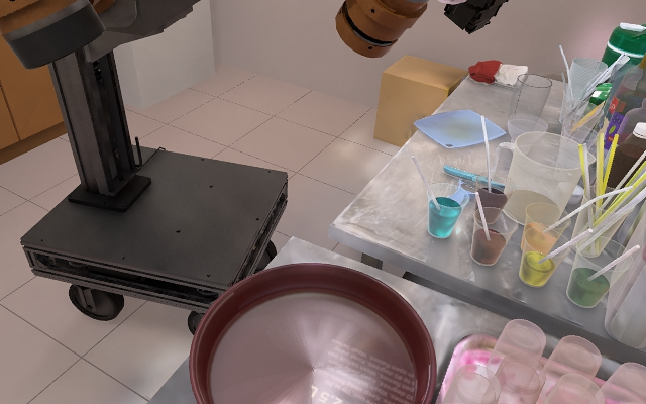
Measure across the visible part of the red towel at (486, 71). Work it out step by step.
True span ~ 9.6 cm
Edges: (469, 74), (499, 70)
Span in the image = sqrt((499 - 469)**2 + (74 - 70)**2) = 30 px
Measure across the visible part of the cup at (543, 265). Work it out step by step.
True span ~ 9.7 cm
Edges: (541, 286), (549, 228)
Span in the image = sqrt((549 - 541)**2 + (286 - 228)**2) = 59 px
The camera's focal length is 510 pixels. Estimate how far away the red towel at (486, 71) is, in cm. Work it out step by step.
Depth = focal length * true span / span in the image = 510 * 9.6 / 30 = 163.2 cm
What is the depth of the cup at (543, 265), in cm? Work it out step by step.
Depth = focal length * true span / span in the image = 510 * 9.7 / 59 = 83.8 cm
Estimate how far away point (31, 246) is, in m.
1.386
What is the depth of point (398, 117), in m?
2.588
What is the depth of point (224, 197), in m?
1.579
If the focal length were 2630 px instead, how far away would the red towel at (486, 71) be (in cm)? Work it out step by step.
Depth = focal length * true span / span in the image = 2630 * 9.6 / 30 = 841.6 cm
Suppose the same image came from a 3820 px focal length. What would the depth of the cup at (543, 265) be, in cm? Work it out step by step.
Depth = focal length * true span / span in the image = 3820 * 9.7 / 59 = 628.0 cm
